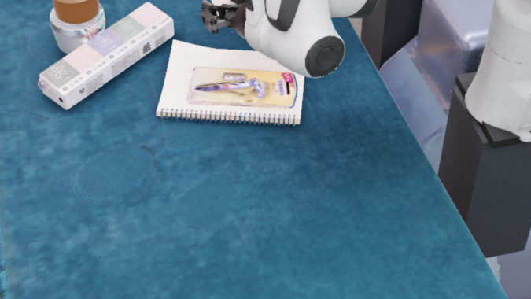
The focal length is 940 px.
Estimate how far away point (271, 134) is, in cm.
158.1
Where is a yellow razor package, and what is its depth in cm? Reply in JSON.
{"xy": [218, 83], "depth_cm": 163.0}
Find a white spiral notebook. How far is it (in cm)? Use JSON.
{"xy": [201, 55], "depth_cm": 171.4}
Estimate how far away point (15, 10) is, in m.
1.81
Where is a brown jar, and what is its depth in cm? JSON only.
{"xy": [93, 7], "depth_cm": 168.0}
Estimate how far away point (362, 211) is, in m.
1.46
